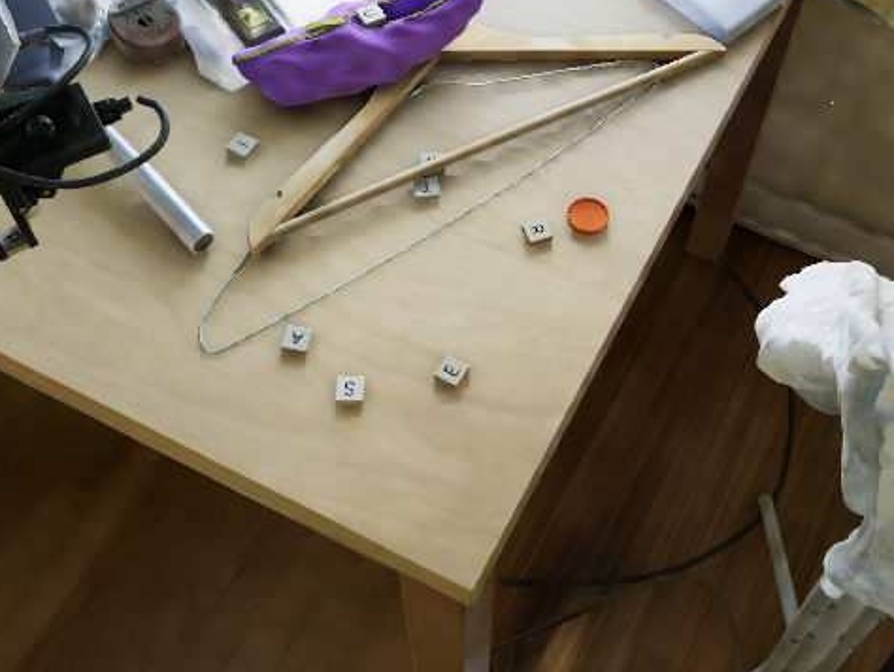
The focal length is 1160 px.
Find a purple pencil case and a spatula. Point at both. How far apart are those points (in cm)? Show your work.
Purple pencil case: pixel (423, 27), depth ≈ 93.9 cm
Spatula: pixel (165, 204), depth ≈ 86.3 cm
Offset across the image ≈ 23.9 cm
Depth offset = 93.9 - 86.3 = 7.6 cm
Straight-line distance = sqrt(offset across the image^2 + depth offset^2) = sqrt(23.9^2 + 7.6^2) = 25.1 cm
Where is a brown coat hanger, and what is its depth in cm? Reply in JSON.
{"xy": [704, 48], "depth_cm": 99.1}
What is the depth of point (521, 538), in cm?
153.7
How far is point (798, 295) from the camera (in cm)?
66.7
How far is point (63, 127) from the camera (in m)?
0.633
